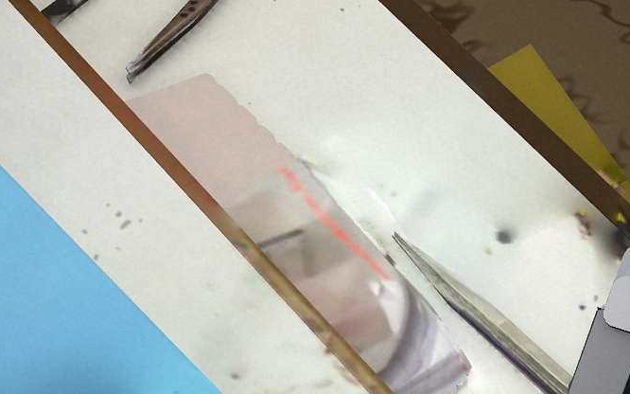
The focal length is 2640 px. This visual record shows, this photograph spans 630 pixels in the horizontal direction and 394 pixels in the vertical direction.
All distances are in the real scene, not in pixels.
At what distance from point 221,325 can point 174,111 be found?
0.174 metres

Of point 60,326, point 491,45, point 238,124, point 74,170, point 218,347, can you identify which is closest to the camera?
point 60,326

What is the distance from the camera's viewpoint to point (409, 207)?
42.98 inches

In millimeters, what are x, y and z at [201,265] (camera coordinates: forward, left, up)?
(996, 43, -26)

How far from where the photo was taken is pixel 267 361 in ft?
3.160

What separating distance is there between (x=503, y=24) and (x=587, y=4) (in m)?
0.079

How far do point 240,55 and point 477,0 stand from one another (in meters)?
1.168

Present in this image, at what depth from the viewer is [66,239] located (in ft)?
2.883

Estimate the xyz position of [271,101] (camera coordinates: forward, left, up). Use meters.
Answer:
(1.136, 0.018, 0.041)

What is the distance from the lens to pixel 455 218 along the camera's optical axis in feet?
3.569

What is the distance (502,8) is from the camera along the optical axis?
2299 millimetres

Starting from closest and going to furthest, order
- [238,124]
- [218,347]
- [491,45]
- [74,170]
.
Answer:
[218,347] < [74,170] < [238,124] < [491,45]

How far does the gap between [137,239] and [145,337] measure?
0.530 feet

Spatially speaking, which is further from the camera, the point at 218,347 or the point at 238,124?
the point at 238,124

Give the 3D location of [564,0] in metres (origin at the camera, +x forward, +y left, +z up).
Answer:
(2.308, -0.217, 0.171)

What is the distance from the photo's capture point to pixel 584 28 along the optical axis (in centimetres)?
228.2

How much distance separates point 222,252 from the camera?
100.1cm

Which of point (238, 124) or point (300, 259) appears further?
point (238, 124)

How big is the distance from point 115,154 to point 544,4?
4.281 ft

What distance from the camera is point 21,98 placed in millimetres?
1060

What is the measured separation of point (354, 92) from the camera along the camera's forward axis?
44.90 inches

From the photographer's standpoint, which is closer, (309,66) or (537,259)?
(537,259)

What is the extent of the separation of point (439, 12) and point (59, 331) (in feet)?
4.830
